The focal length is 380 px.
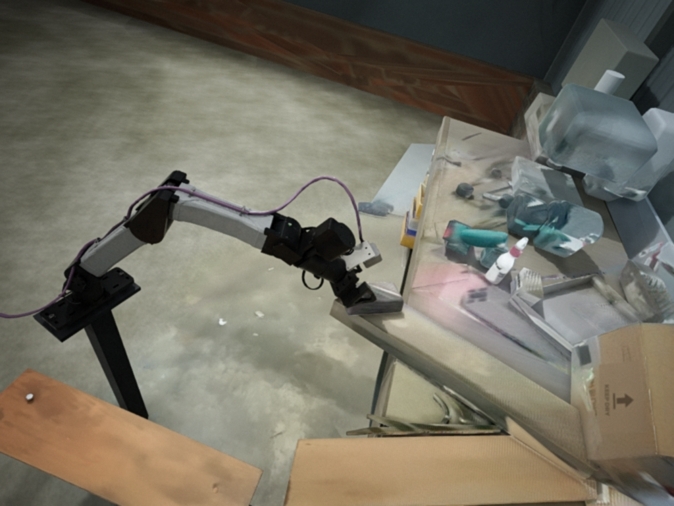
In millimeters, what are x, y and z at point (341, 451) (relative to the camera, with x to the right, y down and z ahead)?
(10, 385, 743)

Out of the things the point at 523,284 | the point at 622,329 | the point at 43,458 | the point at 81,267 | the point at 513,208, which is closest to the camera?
the point at 43,458

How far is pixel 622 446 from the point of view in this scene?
731 mm

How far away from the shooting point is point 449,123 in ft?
6.59

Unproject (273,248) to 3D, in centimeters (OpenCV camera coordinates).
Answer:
(-12.1, -0.9, 73.0)

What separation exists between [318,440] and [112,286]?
2.084 ft

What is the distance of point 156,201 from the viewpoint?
0.67m

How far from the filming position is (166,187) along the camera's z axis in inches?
27.12

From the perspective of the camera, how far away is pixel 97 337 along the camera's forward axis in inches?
39.66

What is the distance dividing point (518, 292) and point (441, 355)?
391 mm

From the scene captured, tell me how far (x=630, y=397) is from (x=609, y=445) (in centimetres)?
10.7

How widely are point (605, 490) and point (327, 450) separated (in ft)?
1.91

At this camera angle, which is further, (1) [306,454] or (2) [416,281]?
(2) [416,281]

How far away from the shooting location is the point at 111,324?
102.9 centimetres

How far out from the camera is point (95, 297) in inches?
35.97

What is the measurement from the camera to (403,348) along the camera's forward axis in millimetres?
897

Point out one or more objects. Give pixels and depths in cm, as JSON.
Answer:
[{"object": "thin grey-green strips", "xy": [391, 430], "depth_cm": 78.5}, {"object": "white squeeze bottle", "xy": [496, 269], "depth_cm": 114.8}]

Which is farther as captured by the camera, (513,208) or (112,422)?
(513,208)
